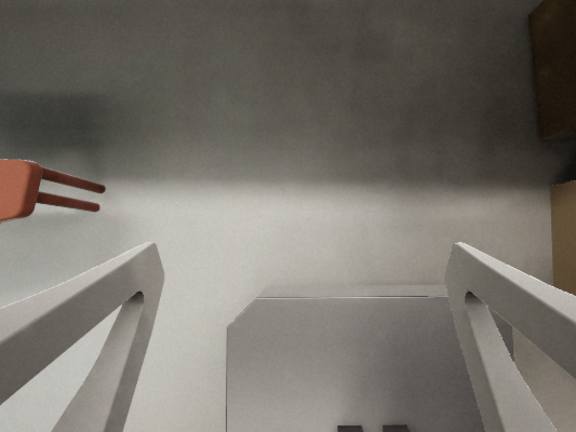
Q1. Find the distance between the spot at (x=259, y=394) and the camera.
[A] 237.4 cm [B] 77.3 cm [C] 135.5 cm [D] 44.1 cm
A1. [B]

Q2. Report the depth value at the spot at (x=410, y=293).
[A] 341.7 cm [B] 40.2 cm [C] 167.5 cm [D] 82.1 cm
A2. [D]

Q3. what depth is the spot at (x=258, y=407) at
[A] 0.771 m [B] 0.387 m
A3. [A]

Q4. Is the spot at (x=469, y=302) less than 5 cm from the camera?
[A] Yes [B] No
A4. [B]

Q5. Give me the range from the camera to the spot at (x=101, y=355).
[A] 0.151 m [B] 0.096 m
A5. [B]

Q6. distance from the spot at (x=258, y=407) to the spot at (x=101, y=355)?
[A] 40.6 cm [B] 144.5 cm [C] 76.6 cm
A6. [C]

